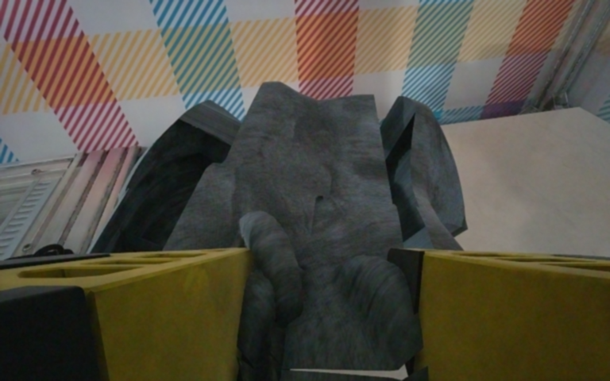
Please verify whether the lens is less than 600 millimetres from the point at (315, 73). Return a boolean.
true
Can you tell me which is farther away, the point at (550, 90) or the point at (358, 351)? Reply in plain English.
Between the point at (550, 90) and the point at (358, 351), the more distant from the lens is the point at (550, 90).
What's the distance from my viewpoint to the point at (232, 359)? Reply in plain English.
Looking through the camera, the point at (232, 359) is about 62 millimetres away.
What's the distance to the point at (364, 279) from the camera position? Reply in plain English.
The point at (364, 279) has a depth from the camera of 73 millimetres.
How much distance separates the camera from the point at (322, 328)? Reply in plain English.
The z-distance from the camera to the point at (322, 328) is 75 millimetres.
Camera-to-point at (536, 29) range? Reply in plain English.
The photo places the point at (536, 29) at a depth of 481 millimetres.
